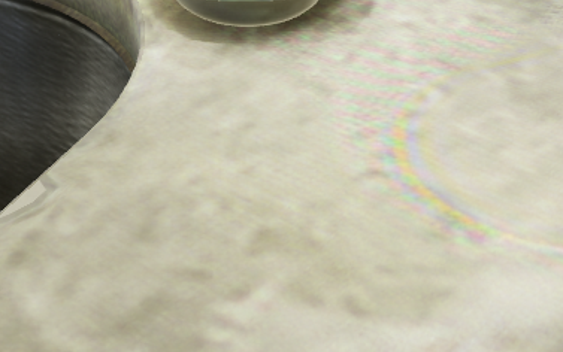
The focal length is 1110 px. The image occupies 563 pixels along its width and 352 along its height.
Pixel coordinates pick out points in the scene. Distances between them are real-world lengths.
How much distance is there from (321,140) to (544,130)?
0.05m

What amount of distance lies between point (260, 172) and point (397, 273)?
0.127 ft

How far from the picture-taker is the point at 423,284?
0.630ft

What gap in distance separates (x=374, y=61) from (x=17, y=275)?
97 mm

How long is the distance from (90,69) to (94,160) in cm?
10.4

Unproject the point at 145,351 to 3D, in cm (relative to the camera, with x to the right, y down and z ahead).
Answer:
(-2.1, 2.8, 18.1)

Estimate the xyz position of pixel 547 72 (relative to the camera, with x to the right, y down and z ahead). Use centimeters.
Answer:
(6.0, -2.4, 24.8)

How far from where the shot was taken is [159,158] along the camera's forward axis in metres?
0.22

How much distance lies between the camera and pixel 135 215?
0.21 metres

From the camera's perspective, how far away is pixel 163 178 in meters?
0.22

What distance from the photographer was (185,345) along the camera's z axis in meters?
0.18

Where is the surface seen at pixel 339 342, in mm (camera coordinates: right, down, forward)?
(10, 27, 181)

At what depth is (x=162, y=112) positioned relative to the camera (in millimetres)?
236

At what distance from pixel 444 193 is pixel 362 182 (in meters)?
0.02

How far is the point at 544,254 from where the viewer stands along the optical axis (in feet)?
0.65

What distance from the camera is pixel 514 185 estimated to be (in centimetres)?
21.4

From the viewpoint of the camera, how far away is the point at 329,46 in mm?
258
